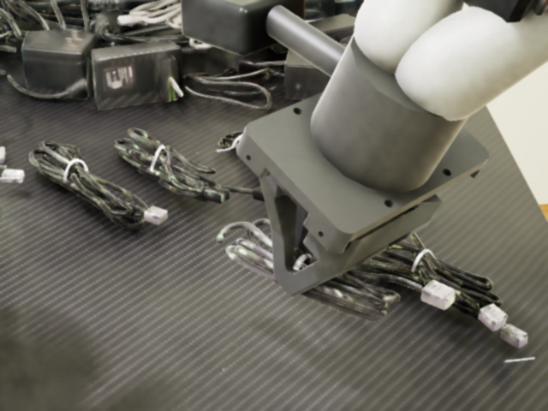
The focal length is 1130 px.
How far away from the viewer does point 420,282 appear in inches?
24.76

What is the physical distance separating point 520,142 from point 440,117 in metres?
1.732

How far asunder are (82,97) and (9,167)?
11.1 cm

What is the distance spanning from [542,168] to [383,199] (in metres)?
1.759

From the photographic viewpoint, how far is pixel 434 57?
0.423 metres

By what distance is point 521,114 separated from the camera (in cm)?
208.7

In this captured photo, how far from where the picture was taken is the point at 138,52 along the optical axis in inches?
32.79

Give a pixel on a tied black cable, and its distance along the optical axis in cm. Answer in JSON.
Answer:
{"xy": [439, 298], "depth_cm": 50.0}

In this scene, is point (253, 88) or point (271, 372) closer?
point (271, 372)

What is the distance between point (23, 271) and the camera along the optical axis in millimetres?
649

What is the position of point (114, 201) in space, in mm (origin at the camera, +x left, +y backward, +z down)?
(96, -676, -2)

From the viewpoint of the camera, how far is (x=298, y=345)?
1.945 ft

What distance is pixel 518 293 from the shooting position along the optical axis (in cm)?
64.0

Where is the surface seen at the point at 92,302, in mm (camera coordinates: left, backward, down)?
(100, -624, 54)

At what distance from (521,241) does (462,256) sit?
0.042m

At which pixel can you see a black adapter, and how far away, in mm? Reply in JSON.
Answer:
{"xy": [48, 75], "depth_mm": 847}

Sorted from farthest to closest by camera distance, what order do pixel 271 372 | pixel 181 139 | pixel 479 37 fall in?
1. pixel 181 139
2. pixel 271 372
3. pixel 479 37

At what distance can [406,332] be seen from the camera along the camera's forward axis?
60.5 cm

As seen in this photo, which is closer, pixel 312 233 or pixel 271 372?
pixel 312 233
